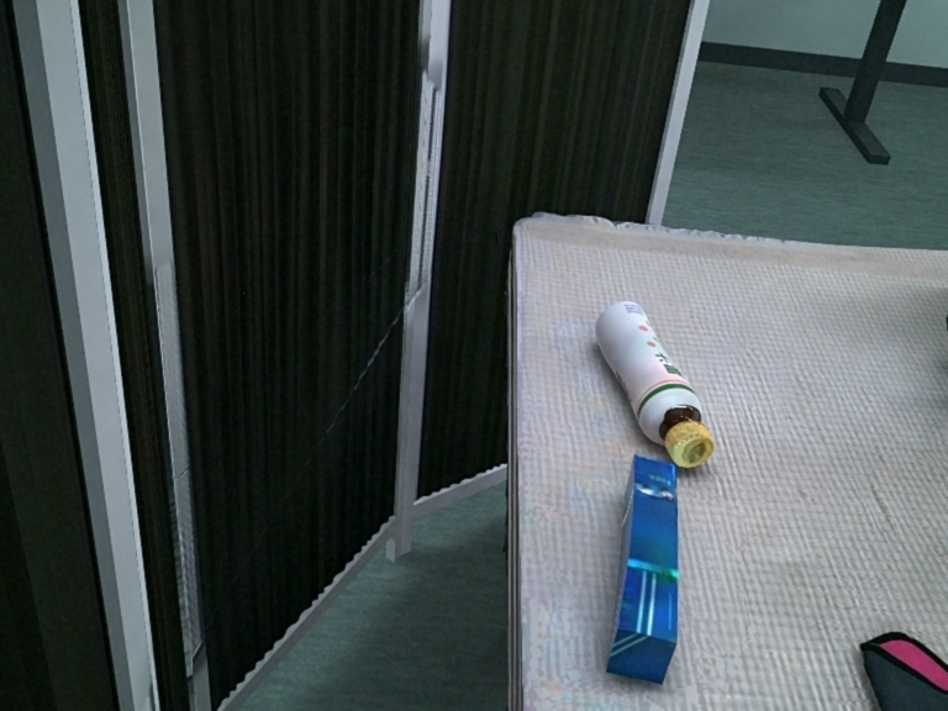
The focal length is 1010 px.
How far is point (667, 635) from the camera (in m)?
0.722
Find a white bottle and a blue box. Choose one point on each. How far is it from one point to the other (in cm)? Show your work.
White bottle: at (675, 404), depth ≈ 94.7 cm
Blue box: at (651, 656), depth ≈ 73.2 cm
Gap across the image ≈ 18.3 cm
Depth gap = 94.7 - 73.2 = 21.5 cm
Total distance = sqrt(gap across the image^2 + depth gap^2) = sqrt(18.3^2 + 21.5^2) = 28.2 cm
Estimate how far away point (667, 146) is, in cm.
161.3
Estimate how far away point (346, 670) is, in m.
1.563
